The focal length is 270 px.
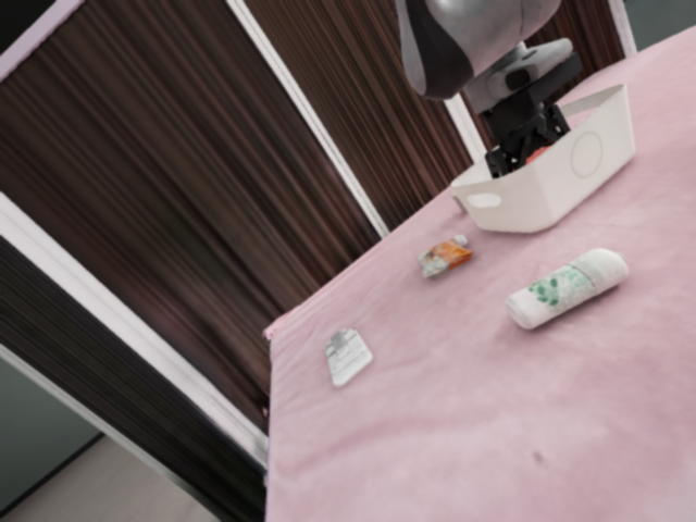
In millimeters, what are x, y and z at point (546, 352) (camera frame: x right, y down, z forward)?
(185, 86, 248)

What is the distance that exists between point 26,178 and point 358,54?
1.028 meters

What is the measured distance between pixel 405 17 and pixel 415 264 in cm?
39.3

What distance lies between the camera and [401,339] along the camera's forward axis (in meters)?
0.389

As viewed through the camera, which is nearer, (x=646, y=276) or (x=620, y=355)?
(x=620, y=355)

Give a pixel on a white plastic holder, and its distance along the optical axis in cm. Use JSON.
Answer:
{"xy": [349, 353], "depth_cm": 40.8}

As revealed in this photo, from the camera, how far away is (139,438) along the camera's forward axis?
887 mm

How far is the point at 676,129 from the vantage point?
401 mm

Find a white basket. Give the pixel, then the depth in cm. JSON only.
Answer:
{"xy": [486, 199], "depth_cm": 51.9}

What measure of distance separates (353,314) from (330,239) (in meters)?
0.362

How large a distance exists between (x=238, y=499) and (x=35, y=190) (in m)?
1.227

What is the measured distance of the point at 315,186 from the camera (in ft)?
2.631

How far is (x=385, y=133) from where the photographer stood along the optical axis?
2.900 ft

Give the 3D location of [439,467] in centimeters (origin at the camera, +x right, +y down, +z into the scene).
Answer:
(7.8, 17.4, 22.4)

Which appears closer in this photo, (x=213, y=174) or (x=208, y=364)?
(x=213, y=174)

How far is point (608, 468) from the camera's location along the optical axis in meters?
0.167

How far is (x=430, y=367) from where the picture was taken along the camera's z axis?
31.7 centimetres

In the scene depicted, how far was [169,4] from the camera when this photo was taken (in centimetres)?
65.5

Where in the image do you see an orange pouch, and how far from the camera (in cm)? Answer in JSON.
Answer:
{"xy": [455, 257], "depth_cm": 45.0}

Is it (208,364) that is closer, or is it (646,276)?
(646,276)
